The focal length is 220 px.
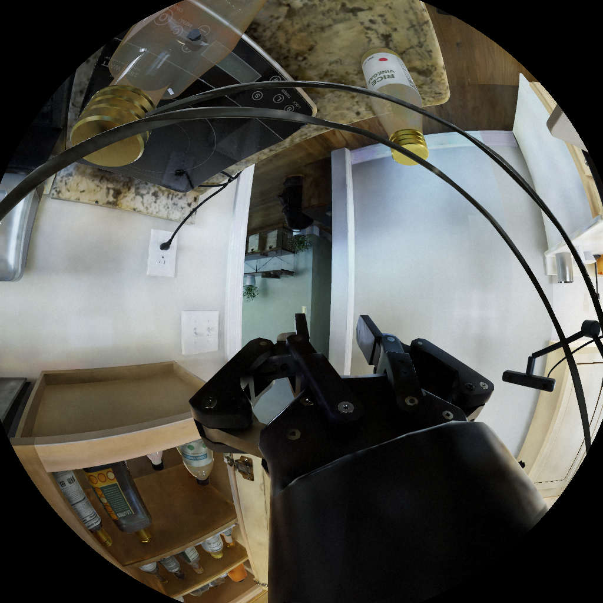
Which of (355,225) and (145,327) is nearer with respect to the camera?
(145,327)

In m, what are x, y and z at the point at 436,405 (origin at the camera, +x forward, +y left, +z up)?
(0.073, -0.056, -0.043)

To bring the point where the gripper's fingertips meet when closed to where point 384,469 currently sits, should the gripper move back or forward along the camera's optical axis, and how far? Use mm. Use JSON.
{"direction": "back", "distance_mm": 139}

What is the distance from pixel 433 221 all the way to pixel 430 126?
702mm

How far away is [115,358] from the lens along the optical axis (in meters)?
0.393

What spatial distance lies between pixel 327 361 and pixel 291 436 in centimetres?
3.9

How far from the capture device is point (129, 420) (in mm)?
244

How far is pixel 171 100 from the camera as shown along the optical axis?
0.530ft

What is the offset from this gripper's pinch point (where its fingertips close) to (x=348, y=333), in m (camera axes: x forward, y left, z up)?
(1.235, -0.279, -0.188)

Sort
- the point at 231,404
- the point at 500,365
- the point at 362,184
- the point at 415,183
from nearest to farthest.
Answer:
the point at 231,404, the point at 500,365, the point at 415,183, the point at 362,184

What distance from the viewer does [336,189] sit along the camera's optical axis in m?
1.457

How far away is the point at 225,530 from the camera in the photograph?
0.964ft

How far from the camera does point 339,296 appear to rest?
4.701ft

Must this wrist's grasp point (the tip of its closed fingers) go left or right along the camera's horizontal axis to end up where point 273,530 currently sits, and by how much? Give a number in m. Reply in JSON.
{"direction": "left", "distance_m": 0.029}

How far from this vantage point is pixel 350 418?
0.207ft

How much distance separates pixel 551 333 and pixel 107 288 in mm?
1914

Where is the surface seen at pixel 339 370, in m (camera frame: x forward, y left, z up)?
(1.412, -0.251, -0.453)

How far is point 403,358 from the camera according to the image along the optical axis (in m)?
0.096

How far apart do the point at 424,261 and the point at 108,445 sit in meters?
1.485

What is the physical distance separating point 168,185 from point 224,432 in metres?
0.501

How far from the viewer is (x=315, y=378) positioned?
0.270ft

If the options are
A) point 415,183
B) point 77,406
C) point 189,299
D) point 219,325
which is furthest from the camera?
point 415,183

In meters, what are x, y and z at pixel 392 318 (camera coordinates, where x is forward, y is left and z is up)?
(1.308, -0.566, -0.108)

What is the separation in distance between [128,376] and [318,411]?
54.7 centimetres

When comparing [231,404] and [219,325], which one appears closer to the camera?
[231,404]

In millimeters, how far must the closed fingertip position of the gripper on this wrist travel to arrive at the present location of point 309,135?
361

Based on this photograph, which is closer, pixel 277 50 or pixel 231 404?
pixel 231 404
